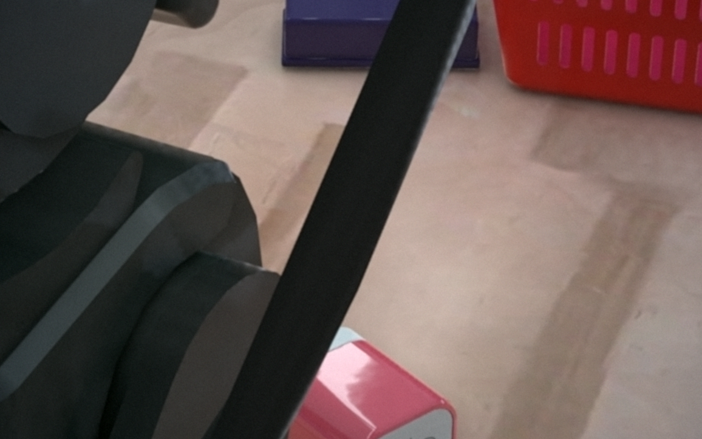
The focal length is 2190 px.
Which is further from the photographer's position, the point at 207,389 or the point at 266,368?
the point at 207,389

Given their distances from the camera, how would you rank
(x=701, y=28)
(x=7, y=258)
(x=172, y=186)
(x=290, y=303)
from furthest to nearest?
(x=701, y=28)
(x=172, y=186)
(x=7, y=258)
(x=290, y=303)

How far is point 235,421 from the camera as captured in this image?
17.4 cm

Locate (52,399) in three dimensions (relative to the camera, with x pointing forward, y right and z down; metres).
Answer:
(0.236, -0.032, 0.019)

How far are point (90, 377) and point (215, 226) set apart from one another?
2.7 cm

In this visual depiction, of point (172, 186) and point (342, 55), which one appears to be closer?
point (172, 186)

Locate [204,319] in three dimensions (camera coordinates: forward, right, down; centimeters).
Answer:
(24.8, -1.7, 1.1)

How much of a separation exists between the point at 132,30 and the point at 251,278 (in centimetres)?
4.3

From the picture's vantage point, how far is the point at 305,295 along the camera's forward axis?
0.173 meters

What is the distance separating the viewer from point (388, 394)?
0.456 meters

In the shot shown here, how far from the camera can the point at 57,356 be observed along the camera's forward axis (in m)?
0.234

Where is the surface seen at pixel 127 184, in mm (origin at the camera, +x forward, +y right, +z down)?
(243, -25, -4)

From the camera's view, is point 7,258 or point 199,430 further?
point 199,430

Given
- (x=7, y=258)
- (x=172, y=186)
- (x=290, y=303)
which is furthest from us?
(x=172, y=186)

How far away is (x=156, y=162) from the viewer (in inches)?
10.06

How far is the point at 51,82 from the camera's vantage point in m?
0.212

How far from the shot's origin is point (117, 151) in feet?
0.796

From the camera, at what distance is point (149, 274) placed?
248 millimetres

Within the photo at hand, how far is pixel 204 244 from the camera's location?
0.258 meters

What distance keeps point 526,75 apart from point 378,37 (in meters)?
0.044

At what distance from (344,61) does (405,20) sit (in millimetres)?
460
